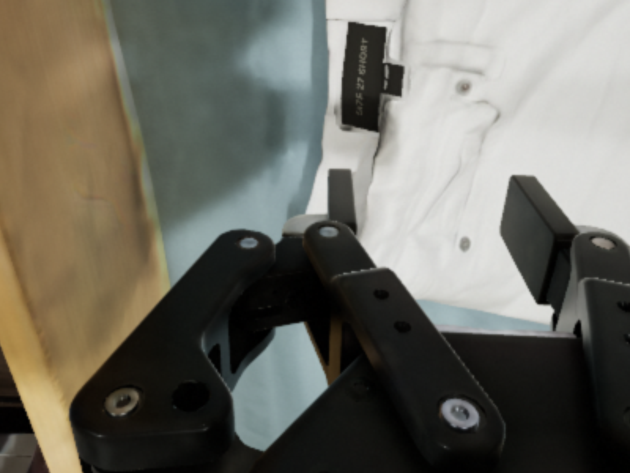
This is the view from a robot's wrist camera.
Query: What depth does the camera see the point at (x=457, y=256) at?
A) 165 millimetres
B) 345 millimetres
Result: B)
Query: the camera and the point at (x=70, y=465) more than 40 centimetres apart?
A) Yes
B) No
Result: B)
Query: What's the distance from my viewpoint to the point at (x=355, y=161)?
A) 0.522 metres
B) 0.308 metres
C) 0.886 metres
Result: B)
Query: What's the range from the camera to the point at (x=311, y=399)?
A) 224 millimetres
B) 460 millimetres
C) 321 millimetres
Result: B)
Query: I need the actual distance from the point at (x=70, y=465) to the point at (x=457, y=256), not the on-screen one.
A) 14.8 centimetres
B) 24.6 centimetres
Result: B)
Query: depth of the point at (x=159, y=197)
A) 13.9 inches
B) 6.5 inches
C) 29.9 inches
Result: A)
